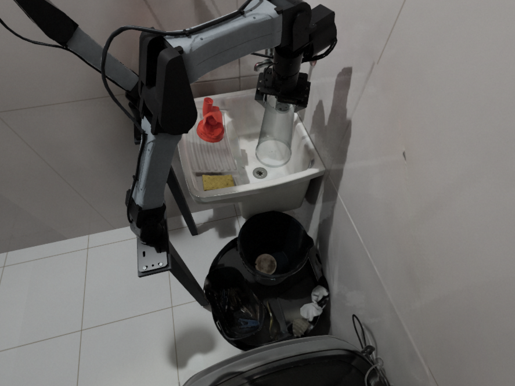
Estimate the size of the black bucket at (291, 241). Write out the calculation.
True size ≈ 25.9 cm
Edges: (251, 217), (294, 273)
Size in the image = sqrt((294 - 251)^2 + (273 - 217)^2) = 71 px
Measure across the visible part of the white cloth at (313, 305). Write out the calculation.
True size ≈ 13.5 cm
Edges: (305, 319), (325, 288)
Size in the image = sqrt((325 - 305)^2 + (319 - 288)^2) = 37 px
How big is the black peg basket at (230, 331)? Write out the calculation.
True size ≈ 28.9 cm
Edges: (210, 271), (252, 334)
Size in the image = sqrt((252 - 210)^2 + (334 - 271)^2) = 76 px
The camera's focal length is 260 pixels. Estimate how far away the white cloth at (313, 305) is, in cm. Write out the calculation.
Depth = focal length * true size / size in the image = 260 * 13.5 / 37 = 94.9 cm
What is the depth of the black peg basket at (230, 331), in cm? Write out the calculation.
Depth = focal length * true size / size in the image = 260 * 28.9 / 76 = 98.9 cm
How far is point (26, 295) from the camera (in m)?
1.51
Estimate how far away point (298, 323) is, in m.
0.94
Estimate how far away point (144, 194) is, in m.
0.52
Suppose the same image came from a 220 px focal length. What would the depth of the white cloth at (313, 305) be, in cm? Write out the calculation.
Depth = focal length * true size / size in the image = 220 * 13.5 / 37 = 80.3 cm
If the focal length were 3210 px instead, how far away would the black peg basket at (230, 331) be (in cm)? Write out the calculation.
Depth = focal length * true size / size in the image = 3210 * 28.9 / 76 = 1220.6 cm
